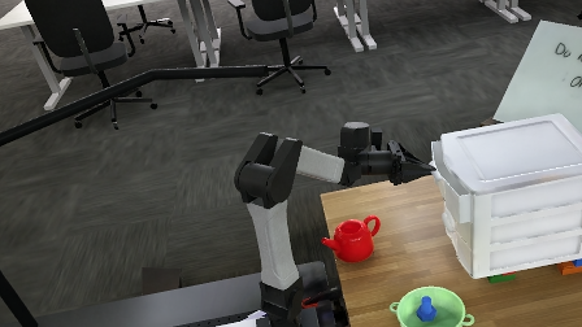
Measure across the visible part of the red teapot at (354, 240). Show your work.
True span: about 15.7 cm
Edge pixels: (336, 256), (379, 219)
Span in the image = sqrt((379 - 336)^2 + (256 - 219)^2) = 57 px
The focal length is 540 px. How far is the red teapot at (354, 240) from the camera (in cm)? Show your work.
Depth = focal length * true span / span in the image = 540 * 15.7 / 57 = 148.7 cm
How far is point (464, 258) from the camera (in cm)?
132.7
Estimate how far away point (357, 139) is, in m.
1.229
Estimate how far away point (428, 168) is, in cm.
126.2
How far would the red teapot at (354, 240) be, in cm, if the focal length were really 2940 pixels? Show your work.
Depth = focal length * true span / span in the image = 2940 * 15.7 / 57 = 809.8 cm
